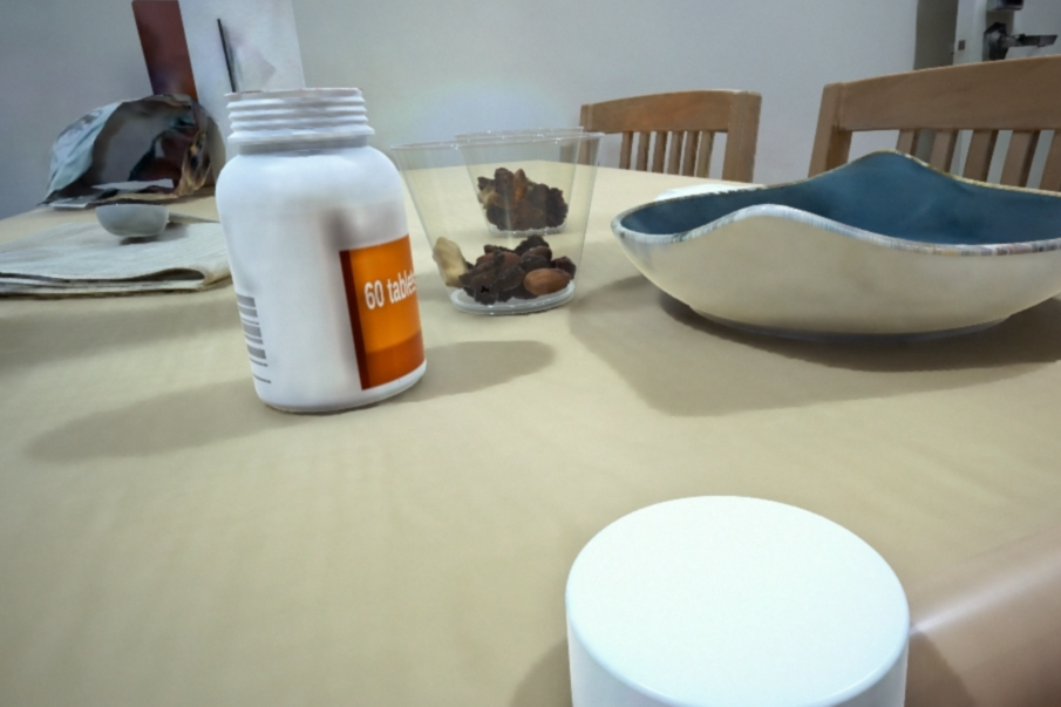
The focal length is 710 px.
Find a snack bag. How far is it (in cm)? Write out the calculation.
Pixel: (176, 124)
Endpoints: (116, 103), (125, 198)
Span in pixels = sqrt((125 - 116)^2 + (198 - 103)^2) = 95 px
Actual span ≈ 12.4 cm
Distance = focal length * actual span / span in pixels = 710 * 12.4 / 95 = 92.7 cm
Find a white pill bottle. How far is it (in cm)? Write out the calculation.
Pixel: (345, 324)
Endpoints: (295, 89), (338, 408)
Span in pixels = sqrt((338 - 295)^2 + (408 - 89)^2) = 322 px
Actual span ≈ 8.6 cm
Distance = focal length * actual span / span in pixels = 710 * 8.6 / 322 = 19.0 cm
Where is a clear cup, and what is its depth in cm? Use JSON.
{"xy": [498, 204], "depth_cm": 26.5}
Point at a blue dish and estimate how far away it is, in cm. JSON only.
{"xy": [784, 251], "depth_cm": 20.2}
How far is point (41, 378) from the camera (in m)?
0.245
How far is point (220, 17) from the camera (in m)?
0.894
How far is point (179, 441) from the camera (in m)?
0.187
